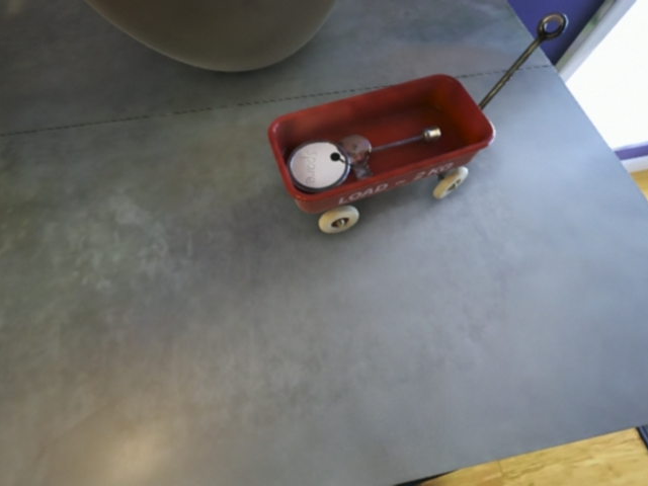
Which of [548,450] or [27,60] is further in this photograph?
[548,450]

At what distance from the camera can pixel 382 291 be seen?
13.8 cm

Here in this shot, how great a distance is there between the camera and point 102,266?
151 millimetres

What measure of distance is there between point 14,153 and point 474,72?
31.5cm

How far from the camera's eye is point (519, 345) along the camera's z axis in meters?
0.12

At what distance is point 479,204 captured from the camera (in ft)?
0.50

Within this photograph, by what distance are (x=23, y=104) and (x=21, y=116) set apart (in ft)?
0.04

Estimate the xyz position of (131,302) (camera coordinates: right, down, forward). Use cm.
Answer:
(-9.6, 3.0, 14.3)

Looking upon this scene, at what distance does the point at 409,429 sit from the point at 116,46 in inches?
12.73

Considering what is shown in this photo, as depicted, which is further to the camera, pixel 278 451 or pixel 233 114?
pixel 233 114

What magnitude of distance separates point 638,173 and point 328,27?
4.899ft

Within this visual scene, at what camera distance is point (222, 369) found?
0.421ft

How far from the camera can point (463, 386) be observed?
4.70 inches

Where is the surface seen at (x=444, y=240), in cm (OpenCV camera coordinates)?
(6.8, -0.1, 14.6)

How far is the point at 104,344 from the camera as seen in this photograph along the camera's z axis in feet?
0.44

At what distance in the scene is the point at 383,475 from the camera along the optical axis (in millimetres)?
109

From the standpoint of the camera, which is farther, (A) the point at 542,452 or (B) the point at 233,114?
(A) the point at 542,452

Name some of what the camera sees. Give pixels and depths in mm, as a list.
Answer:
- key (329, 157): 137 mm
- small metal rod (431, 137): 135 mm
- red trolley (413, 113): 148 mm
